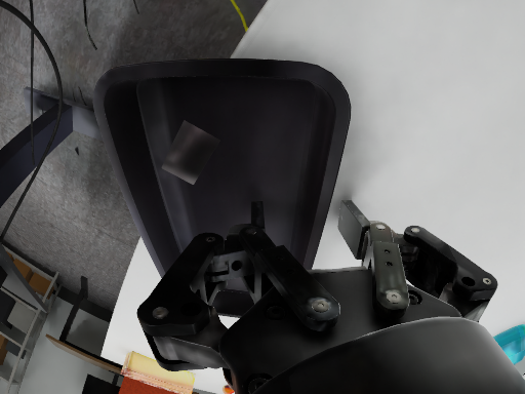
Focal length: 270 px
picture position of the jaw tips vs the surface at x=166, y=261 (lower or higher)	higher
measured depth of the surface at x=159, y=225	18.5cm
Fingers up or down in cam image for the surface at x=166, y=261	down
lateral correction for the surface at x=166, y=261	left
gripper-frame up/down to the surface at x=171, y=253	down 4.6cm
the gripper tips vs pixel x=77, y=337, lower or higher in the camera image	higher
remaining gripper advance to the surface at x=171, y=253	2.3cm
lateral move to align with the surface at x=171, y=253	left 9.8cm
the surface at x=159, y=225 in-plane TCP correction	left 9.8cm and down 1.2cm
